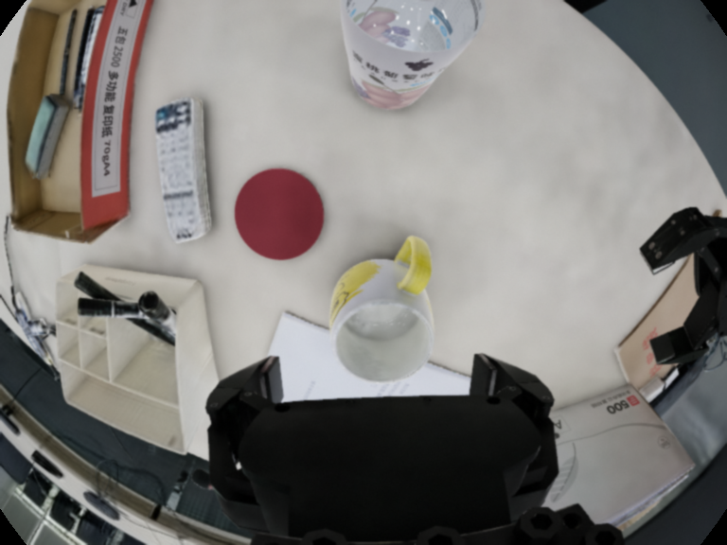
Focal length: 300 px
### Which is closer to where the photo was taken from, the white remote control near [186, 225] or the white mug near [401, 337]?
the white remote control

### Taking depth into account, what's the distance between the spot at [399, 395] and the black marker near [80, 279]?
390 millimeters

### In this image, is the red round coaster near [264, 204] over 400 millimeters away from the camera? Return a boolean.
false

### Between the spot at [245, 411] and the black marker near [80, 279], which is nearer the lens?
the spot at [245, 411]

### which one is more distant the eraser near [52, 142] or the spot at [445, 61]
the eraser near [52, 142]

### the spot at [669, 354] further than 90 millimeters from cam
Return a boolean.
true

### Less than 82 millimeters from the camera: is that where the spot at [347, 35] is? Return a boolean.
false

